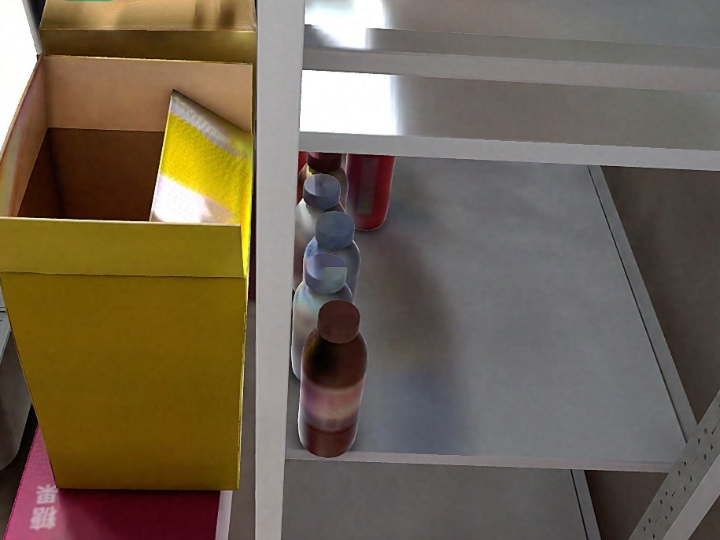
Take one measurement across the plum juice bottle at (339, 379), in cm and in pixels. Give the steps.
Actual size ≈ 6.4 cm
Edge pixels: (300, 373), (364, 383)
Apparent size = √((364 - 300)² + (383 - 373)²) = 65 px
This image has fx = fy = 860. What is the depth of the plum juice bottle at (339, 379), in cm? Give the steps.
Distance = focal length × actual size / apparent size = 860 × 6.4 / 65 = 84.7 cm
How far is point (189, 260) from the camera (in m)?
0.686
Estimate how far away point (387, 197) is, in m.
1.158
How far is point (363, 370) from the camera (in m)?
0.833
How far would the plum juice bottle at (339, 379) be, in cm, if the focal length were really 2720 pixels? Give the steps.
Distance = focal length × actual size / apparent size = 2720 × 6.4 / 65 = 267.8 cm
